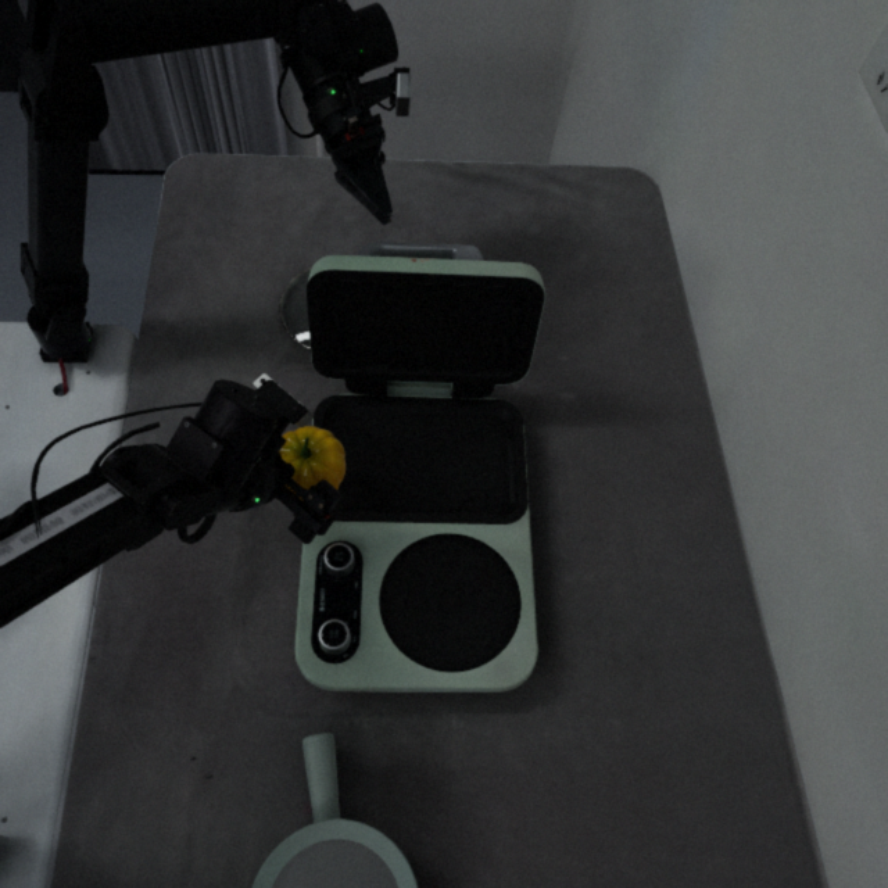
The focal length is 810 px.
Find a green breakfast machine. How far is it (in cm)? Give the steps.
Location: (401, 584)
Opposite edges: (415, 692), (424, 244)
Span in pixels = sqrt((424 - 415)^2 + (692 - 244)^2) = 448 px
Physical span: about 48.8 cm
Depth = focal length * physical span / span in pixels = 810 * 48.8 / 448 = 88.2 cm
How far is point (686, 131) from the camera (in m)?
1.183
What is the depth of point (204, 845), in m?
0.814
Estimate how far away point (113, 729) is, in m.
0.859
